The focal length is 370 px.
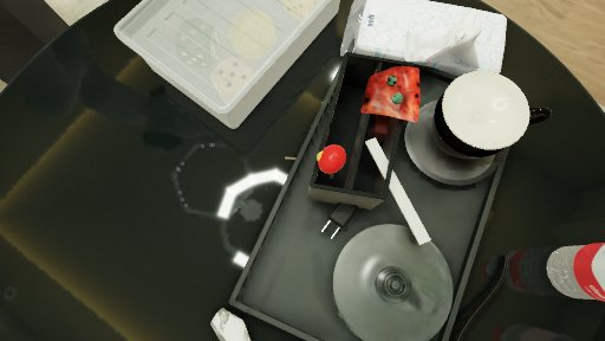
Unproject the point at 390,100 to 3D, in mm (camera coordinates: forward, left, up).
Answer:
(411, -99, 79)

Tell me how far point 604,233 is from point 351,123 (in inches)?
13.76

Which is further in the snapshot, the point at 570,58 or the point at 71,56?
the point at 570,58

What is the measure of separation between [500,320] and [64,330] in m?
0.52

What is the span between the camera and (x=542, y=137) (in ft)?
1.63

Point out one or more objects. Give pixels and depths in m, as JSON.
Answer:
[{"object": "black cup", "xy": [487, 117], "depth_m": 0.414}, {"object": "red wrapped snack", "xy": [404, 97], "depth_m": 0.411}, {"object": "small red ball", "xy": [338, 155], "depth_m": 0.382}, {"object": "white stick", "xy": [402, 197], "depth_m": 0.396}]

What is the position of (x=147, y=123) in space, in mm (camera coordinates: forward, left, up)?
(506, 215, 65)

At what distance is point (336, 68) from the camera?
527 millimetres

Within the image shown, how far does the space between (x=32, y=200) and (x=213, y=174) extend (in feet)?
0.78

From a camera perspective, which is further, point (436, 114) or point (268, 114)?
point (268, 114)

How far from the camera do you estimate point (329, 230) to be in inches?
18.16

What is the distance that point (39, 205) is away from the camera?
47.7cm

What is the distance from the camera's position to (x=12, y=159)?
494 mm

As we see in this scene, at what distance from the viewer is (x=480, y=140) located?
395mm

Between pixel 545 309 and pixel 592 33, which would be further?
pixel 592 33

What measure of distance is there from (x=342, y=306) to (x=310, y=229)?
3.87 inches

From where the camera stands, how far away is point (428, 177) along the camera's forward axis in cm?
46.3

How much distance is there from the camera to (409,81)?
16.44 inches
